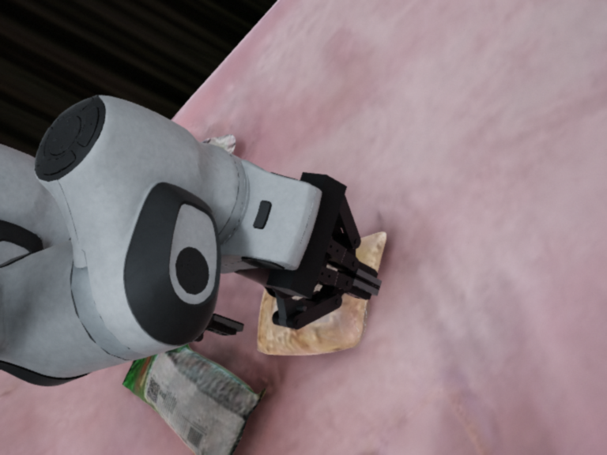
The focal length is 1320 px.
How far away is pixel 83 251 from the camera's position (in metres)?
0.885

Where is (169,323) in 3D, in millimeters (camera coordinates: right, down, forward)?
(-89, 64, 877)

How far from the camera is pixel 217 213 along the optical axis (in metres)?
0.955

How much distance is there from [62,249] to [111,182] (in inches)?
2.83

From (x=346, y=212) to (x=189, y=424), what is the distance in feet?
0.977

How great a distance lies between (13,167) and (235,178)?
233mm

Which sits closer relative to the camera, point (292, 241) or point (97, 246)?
point (97, 246)

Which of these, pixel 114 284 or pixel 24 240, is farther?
pixel 24 240

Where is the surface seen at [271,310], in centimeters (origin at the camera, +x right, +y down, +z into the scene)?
(-3.0, 7.7, 122.9)

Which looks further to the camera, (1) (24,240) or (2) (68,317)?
(1) (24,240)

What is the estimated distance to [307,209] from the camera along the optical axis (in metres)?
0.954

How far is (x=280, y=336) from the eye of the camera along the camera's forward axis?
1222mm

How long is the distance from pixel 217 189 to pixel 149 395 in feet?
1.428

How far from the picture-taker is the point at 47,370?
94.1 centimetres

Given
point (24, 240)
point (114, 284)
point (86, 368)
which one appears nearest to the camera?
point (114, 284)

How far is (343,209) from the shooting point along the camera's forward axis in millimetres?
1093

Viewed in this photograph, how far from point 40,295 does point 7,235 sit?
18.2 centimetres

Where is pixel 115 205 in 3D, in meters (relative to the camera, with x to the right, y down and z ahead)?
(-0.126, -0.015, 0.881)

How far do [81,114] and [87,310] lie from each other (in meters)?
0.135

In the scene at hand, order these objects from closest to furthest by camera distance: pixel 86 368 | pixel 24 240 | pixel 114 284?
pixel 114 284
pixel 86 368
pixel 24 240

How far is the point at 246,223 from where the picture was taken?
0.967 metres

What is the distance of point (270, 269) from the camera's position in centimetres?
102.2

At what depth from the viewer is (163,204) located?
890 millimetres
